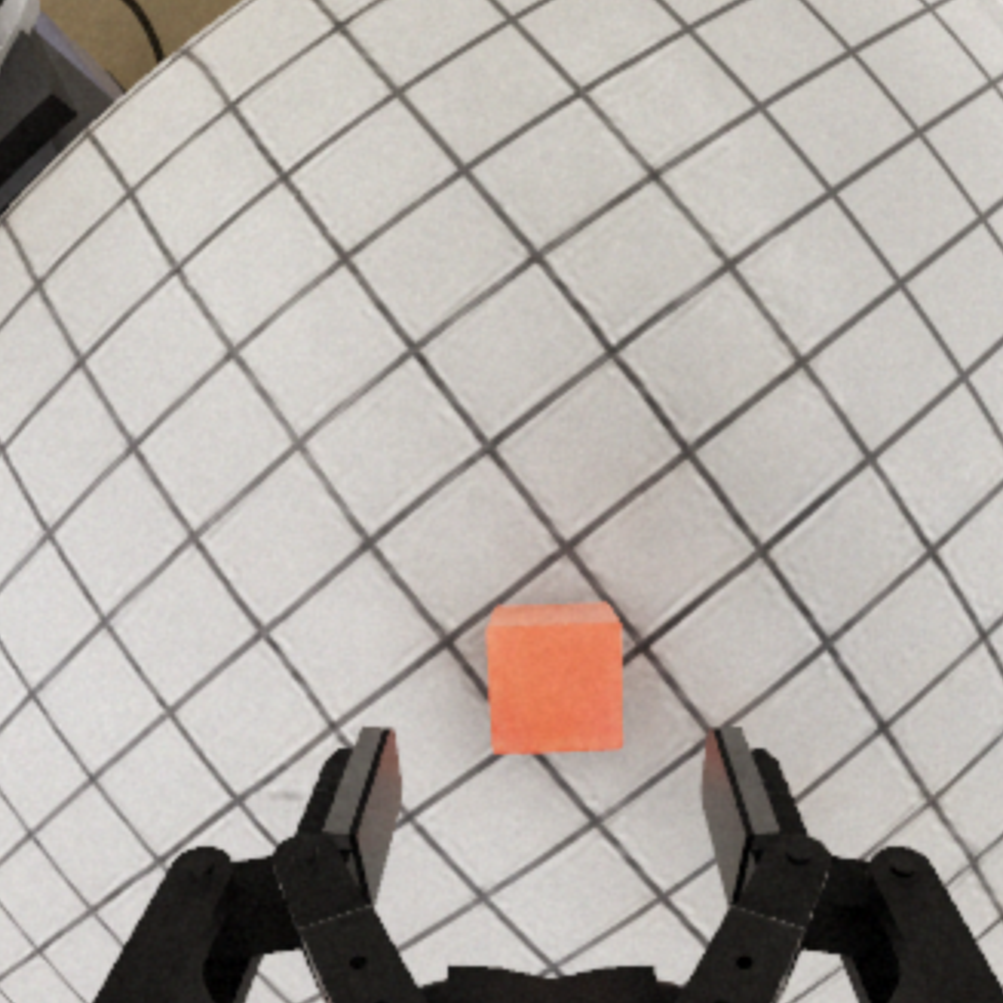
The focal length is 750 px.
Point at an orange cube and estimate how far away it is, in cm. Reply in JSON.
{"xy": [565, 694], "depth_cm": 19.4}
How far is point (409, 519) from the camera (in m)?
0.226
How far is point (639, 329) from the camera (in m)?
0.225
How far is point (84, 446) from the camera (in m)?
0.224
